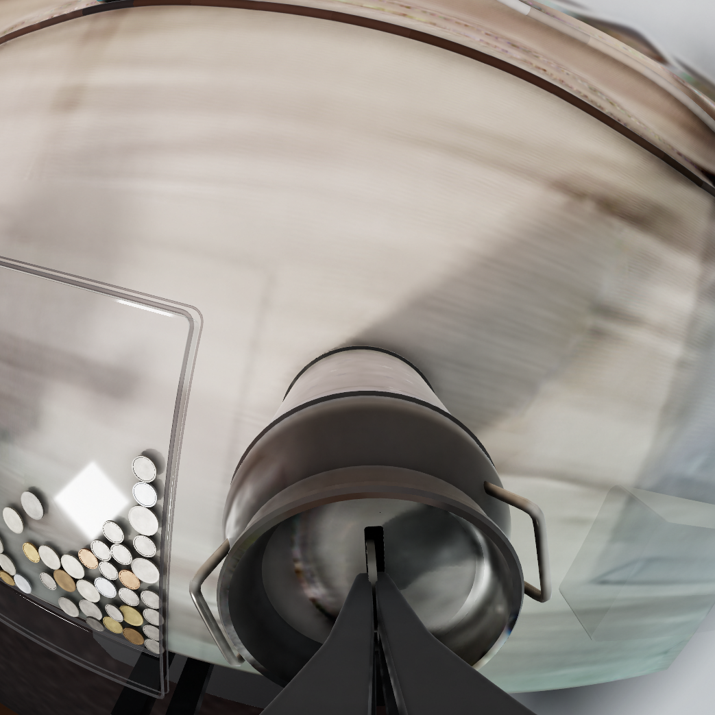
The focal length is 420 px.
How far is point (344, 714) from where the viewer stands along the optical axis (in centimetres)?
4.0

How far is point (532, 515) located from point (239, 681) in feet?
3.851

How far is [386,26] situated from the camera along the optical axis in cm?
18.9

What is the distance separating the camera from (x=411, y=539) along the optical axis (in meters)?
0.104

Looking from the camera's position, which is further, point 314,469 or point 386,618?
point 314,469

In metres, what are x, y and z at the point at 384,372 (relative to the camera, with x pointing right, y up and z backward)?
(0.011, -0.006, -0.172)

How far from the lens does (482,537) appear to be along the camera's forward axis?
0.101 metres

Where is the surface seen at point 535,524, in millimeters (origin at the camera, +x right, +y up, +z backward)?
(42, -40, -89)

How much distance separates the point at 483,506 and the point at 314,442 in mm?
47

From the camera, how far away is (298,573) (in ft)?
0.344

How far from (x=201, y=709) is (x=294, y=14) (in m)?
1.985

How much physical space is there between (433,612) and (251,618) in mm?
53

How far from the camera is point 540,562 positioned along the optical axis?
0.091 meters

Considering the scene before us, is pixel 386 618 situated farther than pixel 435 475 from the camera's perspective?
No

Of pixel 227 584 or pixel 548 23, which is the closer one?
pixel 227 584

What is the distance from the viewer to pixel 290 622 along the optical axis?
108 mm

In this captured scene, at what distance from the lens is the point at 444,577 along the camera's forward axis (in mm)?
106
